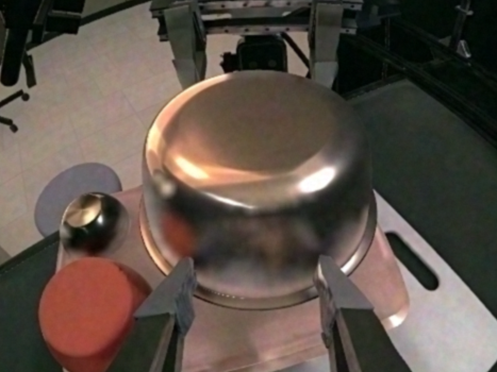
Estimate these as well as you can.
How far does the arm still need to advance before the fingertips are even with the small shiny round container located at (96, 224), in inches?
roughly 2.2in
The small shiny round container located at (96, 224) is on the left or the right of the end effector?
left
